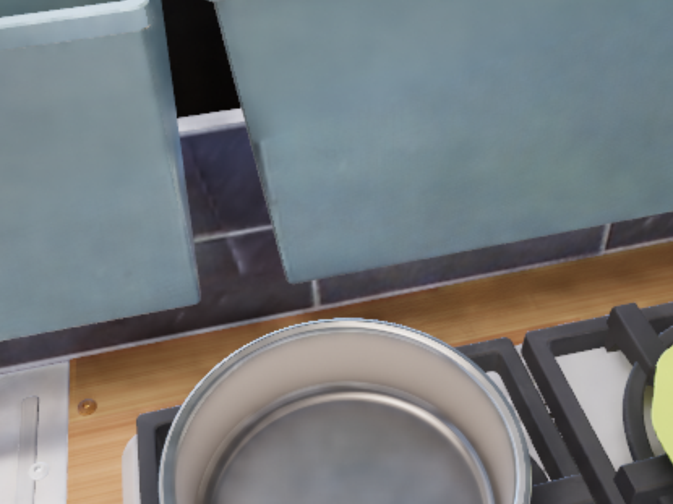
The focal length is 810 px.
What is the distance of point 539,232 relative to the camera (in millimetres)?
291

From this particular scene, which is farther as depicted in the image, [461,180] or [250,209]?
[250,209]

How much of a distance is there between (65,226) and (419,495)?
0.13 m

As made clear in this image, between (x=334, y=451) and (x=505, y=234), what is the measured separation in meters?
0.10

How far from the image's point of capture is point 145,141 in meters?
0.22

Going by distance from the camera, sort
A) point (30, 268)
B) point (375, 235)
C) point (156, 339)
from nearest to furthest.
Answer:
point (30, 268)
point (375, 235)
point (156, 339)

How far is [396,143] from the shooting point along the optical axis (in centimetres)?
24.3

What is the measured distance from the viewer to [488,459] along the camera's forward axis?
23.8 centimetres

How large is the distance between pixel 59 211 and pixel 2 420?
0.364ft

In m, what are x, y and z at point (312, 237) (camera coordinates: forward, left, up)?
(0.265, 0.008, 0.005)

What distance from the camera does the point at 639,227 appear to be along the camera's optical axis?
346 mm

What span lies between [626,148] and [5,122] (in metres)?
0.19

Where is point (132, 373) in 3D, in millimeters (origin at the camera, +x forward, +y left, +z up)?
(314, 80, -47)

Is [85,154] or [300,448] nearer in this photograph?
[85,154]

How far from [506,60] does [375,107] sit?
3.9 cm

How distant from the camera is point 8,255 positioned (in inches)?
9.43

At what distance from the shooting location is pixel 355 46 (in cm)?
21.4

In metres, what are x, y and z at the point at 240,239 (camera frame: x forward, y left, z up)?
(0.300, 0.036, 0.005)

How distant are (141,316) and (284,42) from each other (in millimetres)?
147

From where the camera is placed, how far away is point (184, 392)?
30.7 cm

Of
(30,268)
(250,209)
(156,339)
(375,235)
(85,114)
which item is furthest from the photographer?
(156,339)

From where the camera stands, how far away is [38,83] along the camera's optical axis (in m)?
0.20

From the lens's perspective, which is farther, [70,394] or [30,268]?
[70,394]
